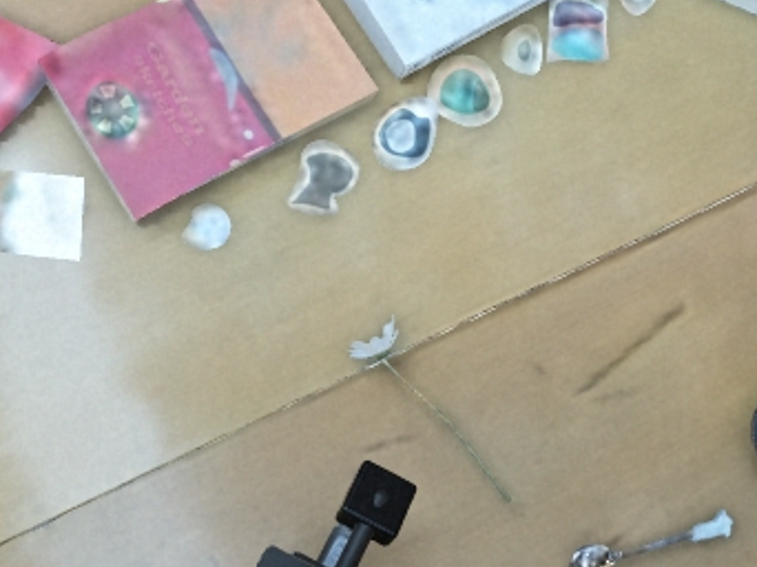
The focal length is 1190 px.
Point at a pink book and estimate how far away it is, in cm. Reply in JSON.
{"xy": [147, 98], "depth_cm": 95.2}
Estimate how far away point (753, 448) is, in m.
0.997
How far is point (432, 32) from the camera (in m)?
1.012
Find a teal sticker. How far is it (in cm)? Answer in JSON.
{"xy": [461, 89], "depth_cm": 103.8}
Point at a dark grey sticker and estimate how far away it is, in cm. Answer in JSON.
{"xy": [324, 180], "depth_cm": 98.8}
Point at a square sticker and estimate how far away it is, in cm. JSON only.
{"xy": [574, 9], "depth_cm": 108.4}
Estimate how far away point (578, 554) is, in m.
0.958
